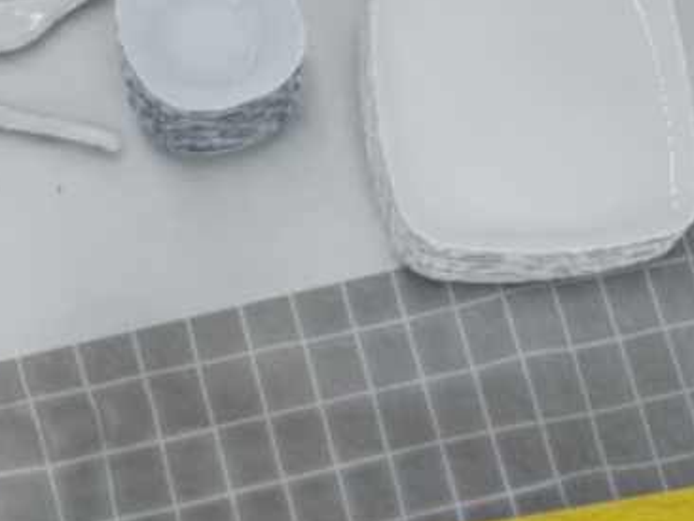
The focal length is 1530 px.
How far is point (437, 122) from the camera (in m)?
1.110
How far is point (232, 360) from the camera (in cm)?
109.5
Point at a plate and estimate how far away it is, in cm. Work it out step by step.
Position in the image: (586, 137)
Edges: (375, 112), (691, 91)
Apparent size = √((691 - 375)² + (112 - 91)²) = 317 px
Actual size ≈ 23.9 cm
Depth = focal length × actual size / apparent size = 1530 × 23.9 / 317 = 115.4 cm
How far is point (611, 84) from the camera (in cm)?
114.1
